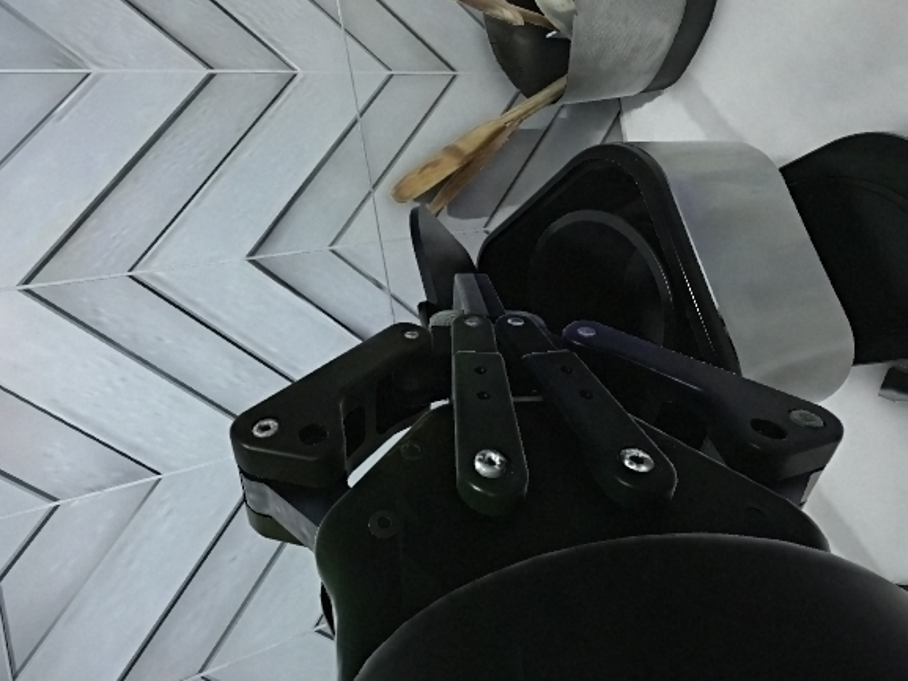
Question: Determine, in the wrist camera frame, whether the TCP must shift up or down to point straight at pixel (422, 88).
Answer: up

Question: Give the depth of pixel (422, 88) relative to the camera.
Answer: 409 mm

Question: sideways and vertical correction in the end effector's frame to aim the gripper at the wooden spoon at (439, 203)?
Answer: 8 mm to the right, 14 mm down

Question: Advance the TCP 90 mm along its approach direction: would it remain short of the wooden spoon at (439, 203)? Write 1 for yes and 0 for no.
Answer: 1

